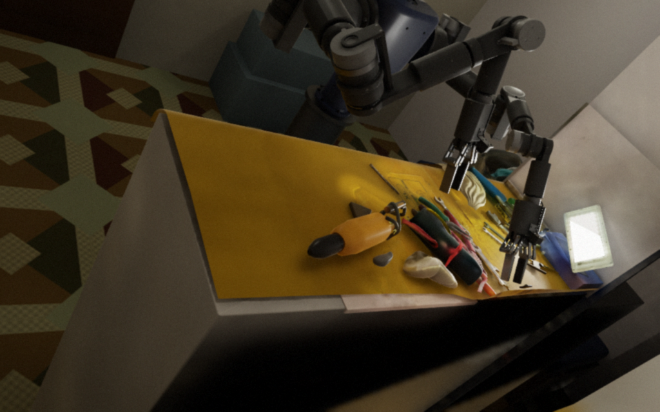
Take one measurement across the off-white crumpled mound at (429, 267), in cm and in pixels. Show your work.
Actual size ~ 10.9 cm
Endpoints: (405, 260), (452, 274)
Apparent size = sqrt((452 - 405)**2 + (274 - 260)**2) = 49 px
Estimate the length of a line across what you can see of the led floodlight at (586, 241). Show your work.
Actual size ~ 13.7 cm
Endpoints: (561, 248), (607, 237)
Apparent size = sqrt((607 - 561)**2 + (248 - 237)**2) = 47 px
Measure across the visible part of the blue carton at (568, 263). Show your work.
Actual size ~ 20.1 cm
Endpoints: (545, 235), (589, 288)
Apparent size = sqrt((589 - 545)**2 + (288 - 235)**2) = 69 px
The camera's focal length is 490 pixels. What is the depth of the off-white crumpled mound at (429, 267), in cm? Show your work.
Depth = focal length * actual size / apparent size = 490 * 10.9 / 49 = 109.0 cm
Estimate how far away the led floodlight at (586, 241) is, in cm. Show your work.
Depth = focal length * actual size / apparent size = 490 * 13.7 / 47 = 142.8 cm
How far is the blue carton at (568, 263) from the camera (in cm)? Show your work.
Depth = focal length * actual size / apparent size = 490 * 20.1 / 69 = 142.7 cm
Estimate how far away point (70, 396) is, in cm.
136.7
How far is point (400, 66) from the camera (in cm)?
149.2
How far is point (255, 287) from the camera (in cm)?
82.6
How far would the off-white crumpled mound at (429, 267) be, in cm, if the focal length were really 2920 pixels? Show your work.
Depth = focal length * actual size / apparent size = 2920 * 10.9 / 49 = 649.6 cm
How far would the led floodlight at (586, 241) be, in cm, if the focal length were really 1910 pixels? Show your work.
Depth = focal length * actual size / apparent size = 1910 * 13.7 / 47 = 556.7 cm
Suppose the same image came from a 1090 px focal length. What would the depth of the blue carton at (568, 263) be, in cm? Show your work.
Depth = focal length * actual size / apparent size = 1090 * 20.1 / 69 = 317.5 cm
